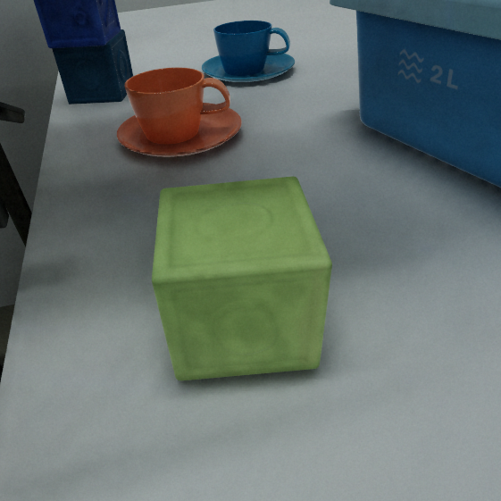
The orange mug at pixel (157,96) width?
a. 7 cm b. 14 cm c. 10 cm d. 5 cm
a
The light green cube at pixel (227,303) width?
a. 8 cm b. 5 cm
b
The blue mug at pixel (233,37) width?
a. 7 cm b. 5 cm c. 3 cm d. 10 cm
a
